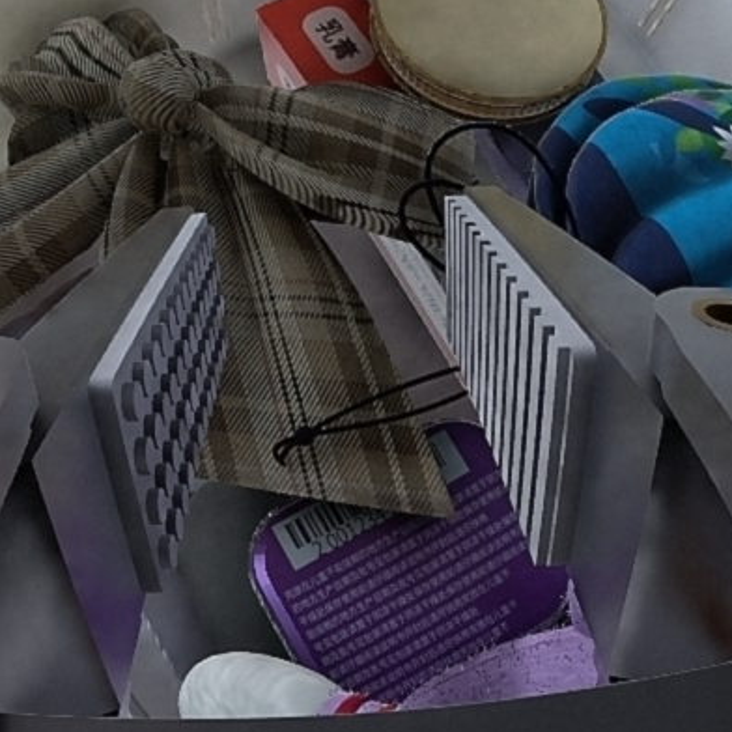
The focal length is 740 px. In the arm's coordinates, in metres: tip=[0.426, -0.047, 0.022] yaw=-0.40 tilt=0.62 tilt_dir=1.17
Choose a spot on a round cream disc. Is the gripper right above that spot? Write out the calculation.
Round cream disc: pixel (505, 0)
Spot straight below the gripper: (336, 323)
Error right in the image ≈ 0.041 m
Error up in the image ≈ 0.068 m
Image right, in the arm's axes = (cos(yaw), sin(yaw)) = (cos(-0.40), sin(-0.40)) = (0.921, -0.389)
Image up, in the arm's axes = (-sin(yaw), cos(yaw)) = (0.389, 0.921)
Move = error right * image right + error up * image up = 0.041 * (0.921, -0.389) + 0.068 * (0.389, 0.921) = (0.064, 0.047) m
Goal = tip + move = (0.426, -0.047) + (0.064, 0.047) = (0.490, 0.000) m
Distance to move = sqrt(0.064^2 + 0.047^2) = 0.079 m
Lined up (within 0.02 m)? 0.079 >= 0.02, so no
